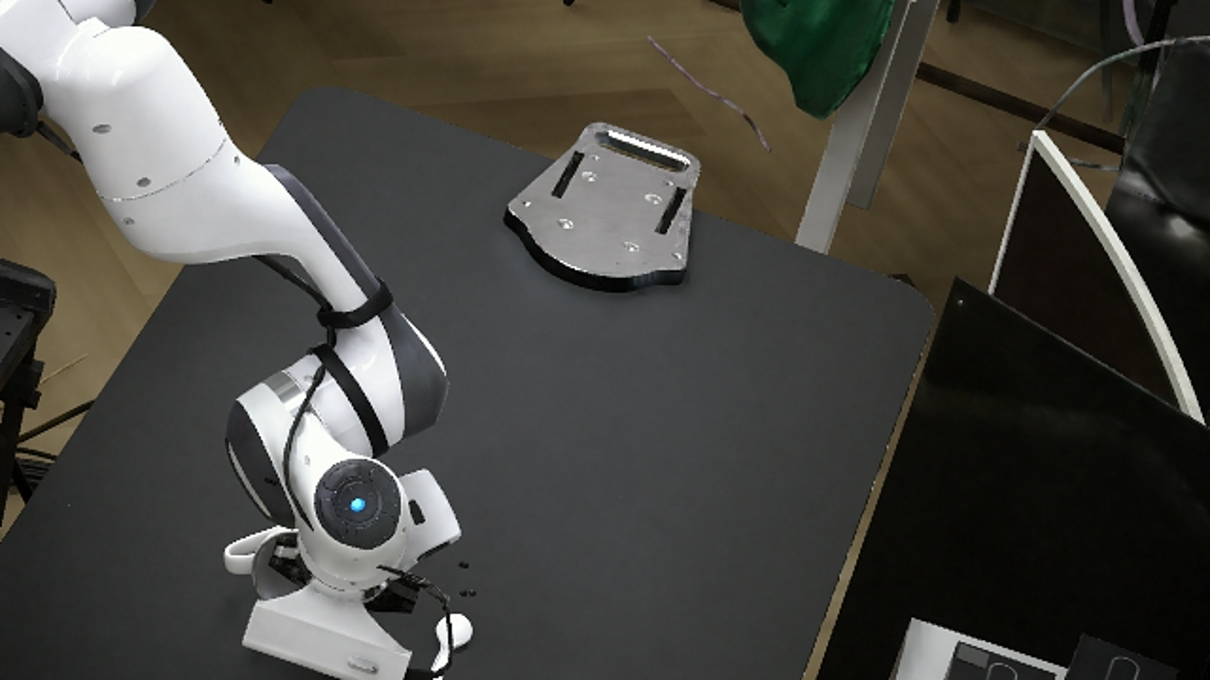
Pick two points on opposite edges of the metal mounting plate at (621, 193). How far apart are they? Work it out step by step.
Actual size ≈ 17.0 cm
Edges: (529, 183), (687, 236)
Size in the image = sqrt((687 - 529)^2 + (236 - 183)^2) = 167 px
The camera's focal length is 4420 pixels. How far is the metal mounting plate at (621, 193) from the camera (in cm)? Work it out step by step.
Distance = focal length * actual size / size in the image = 4420 * 17.0 / 167 = 449.9 cm
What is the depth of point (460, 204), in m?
4.47
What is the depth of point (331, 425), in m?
3.49
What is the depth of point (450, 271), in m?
4.37
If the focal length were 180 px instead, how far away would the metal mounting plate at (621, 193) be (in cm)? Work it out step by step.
Distance = focal length * actual size / size in the image = 180 * 17.0 / 167 = 18.3 cm
